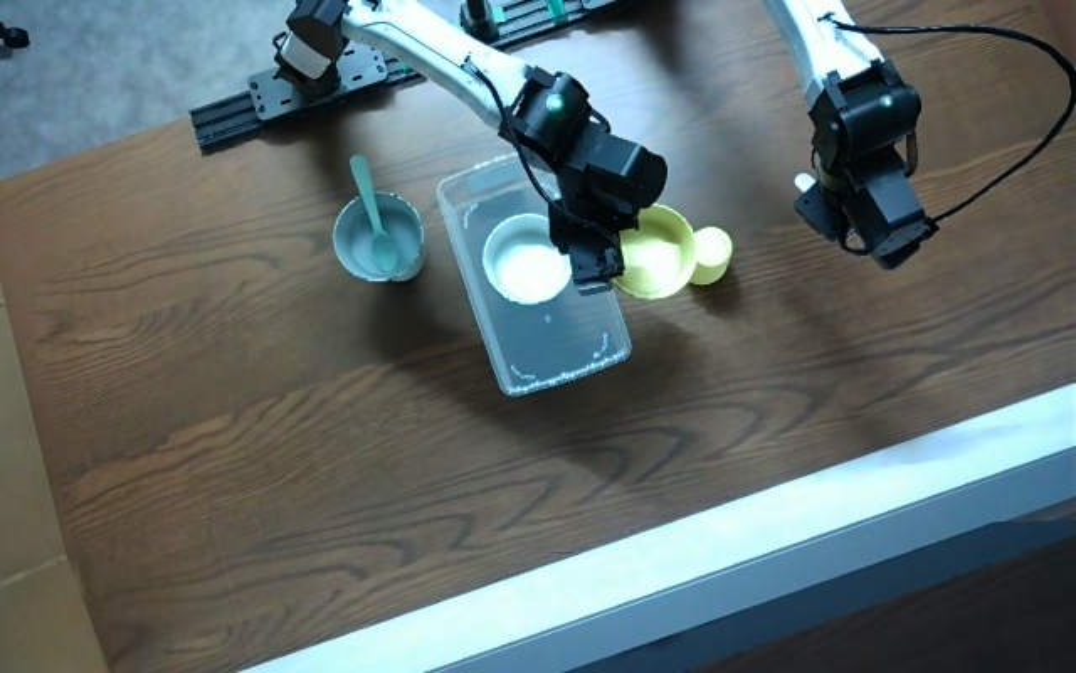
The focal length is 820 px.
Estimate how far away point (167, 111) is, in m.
2.02
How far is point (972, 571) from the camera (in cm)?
67.0
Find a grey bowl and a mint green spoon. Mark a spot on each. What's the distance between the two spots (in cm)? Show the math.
Grey bowl: pixel (389, 206), depth ≈ 111.8 cm
Mint green spoon: pixel (382, 241), depth ≈ 111.0 cm
Gap across the image ≈ 5.0 cm
Depth gap = 111.8 − 111.0 = 0.8 cm
Straight-line distance = √(gap across the image² + depth gap²) = √(5.0² + 0.8²) = 5.1 cm
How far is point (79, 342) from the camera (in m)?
1.21
